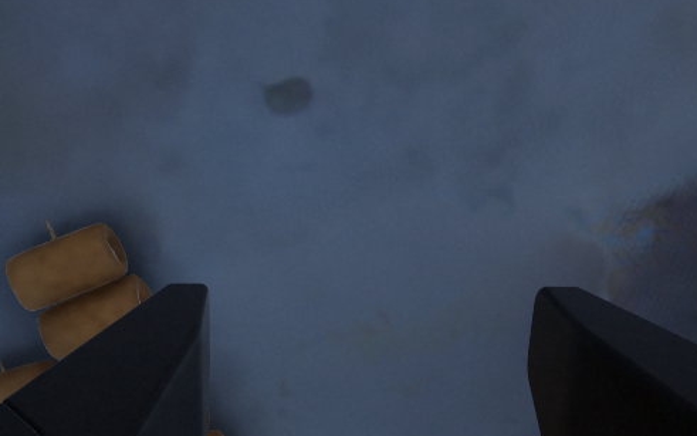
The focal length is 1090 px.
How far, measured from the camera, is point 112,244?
0.36 meters

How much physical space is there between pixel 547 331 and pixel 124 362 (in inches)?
1.72

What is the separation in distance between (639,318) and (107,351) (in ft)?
0.16

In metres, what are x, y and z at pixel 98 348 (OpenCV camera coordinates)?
(-0.020, 0.011, 0.087)

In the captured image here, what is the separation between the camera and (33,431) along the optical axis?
7.1 cm

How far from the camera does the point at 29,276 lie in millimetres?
352

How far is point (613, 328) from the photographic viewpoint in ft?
0.32

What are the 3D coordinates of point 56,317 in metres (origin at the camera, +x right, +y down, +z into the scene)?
(-0.098, 0.033, 0.360)

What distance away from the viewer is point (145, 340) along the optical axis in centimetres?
9.0

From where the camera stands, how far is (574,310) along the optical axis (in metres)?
0.10

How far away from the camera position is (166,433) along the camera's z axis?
8.2cm

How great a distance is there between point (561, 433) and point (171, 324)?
0.124 ft

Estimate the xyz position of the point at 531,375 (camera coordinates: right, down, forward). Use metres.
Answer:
(0.019, 0.016, 0.113)

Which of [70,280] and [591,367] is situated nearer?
[591,367]

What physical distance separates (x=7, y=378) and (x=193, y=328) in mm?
298

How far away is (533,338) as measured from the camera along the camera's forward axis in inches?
4.43

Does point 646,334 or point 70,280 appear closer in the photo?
point 646,334

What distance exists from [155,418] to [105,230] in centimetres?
28.7

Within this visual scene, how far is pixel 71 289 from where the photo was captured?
0.36 meters
